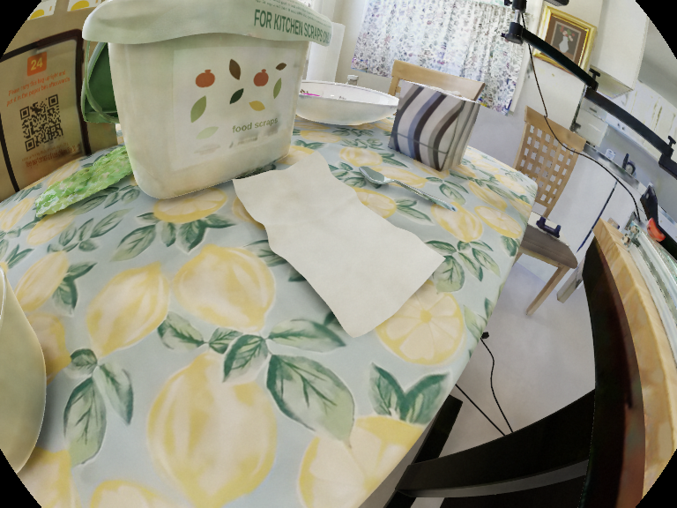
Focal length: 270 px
[request] Can you tell me whether the chair at pixel (537, 117) or the green plastic bag at pixel (64, 196) is closer to the camera?
Options: the chair | the green plastic bag
[reply] the green plastic bag
[request] is the striped tissue box at pixel (450, 121) behind the white dish at pixel (316, 108) depth-wise
Options: No | Yes
[reply] No
[request] Range to the steel spoon at pixel (365, 170)?
Options: 34.1 cm | 72.7 cm
[reply] 34.1 cm
[request] Along the viewing direction, how far away is the spot at pixel (150, 147)?
Options: 42.1 cm | 28.7 cm | 19.6 cm | 13.4 cm
[reply] 19.6 cm
[request] what is distance between the green plastic bag at pixel (64, 196) and the steel spoon at pixel (365, 170)
Options: 41.2 cm | 28.4 cm | 59.7 cm
[reply] 41.2 cm
[request] From where this photo was taken, how far away is the white napkin at pixel (308, 236)?
Options: 14.8 cm | 22.8 cm
[reply] 22.8 cm
[request] What's the distance from my viewpoint to the spot at pixel (194, 149)?
Options: 22.6 cm | 43.7 cm
[reply] 22.6 cm
